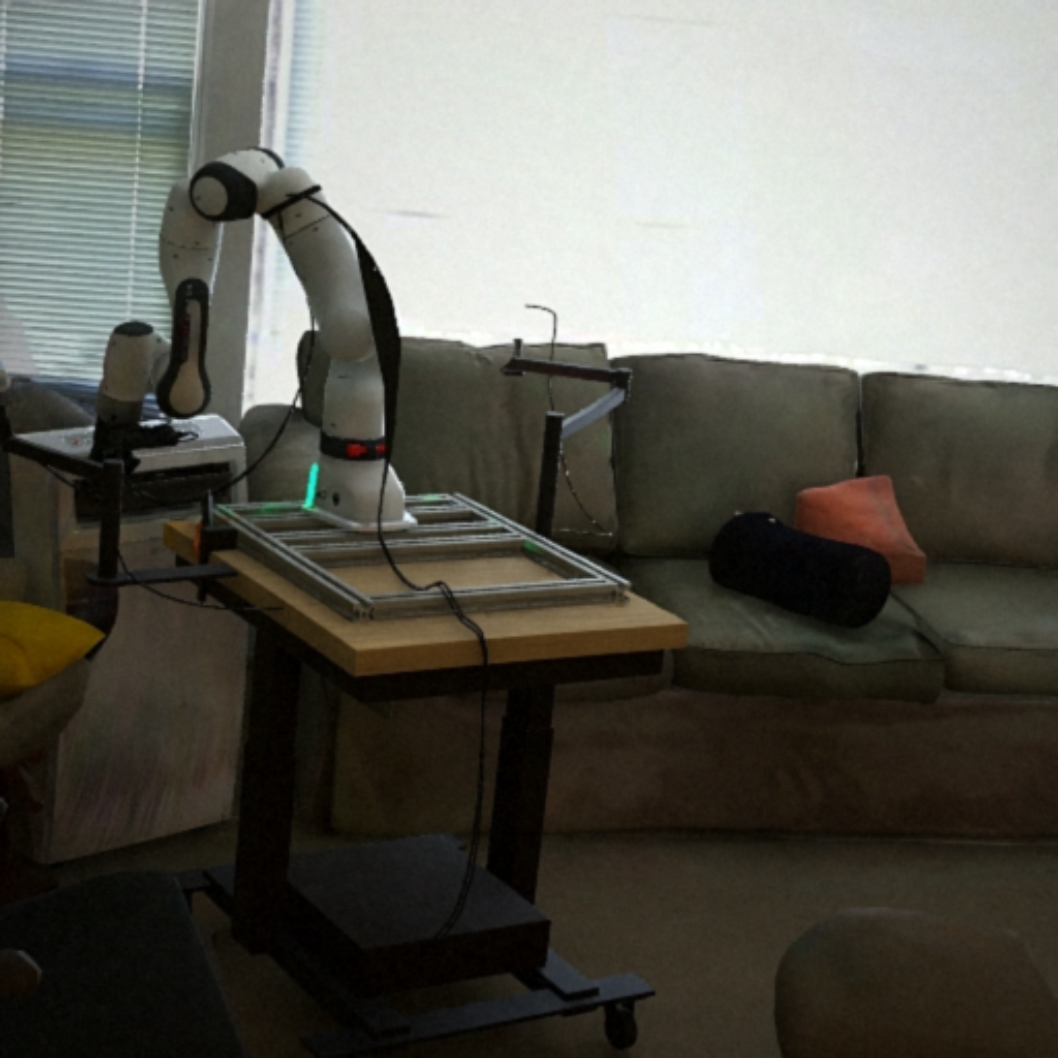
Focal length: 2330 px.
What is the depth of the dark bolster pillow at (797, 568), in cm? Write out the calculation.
Physical span ≈ 41.1 cm
Endpoints: (715, 539), (886, 600)
Apparent span = sqrt((886 - 715)^2 + (600 - 539)^2) = 182 px
Depth = focal length * physical span / apparent span = 2330 * 41.1 / 182 = 526.2 cm
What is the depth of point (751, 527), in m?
5.18
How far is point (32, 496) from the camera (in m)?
4.34
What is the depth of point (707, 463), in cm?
545.9
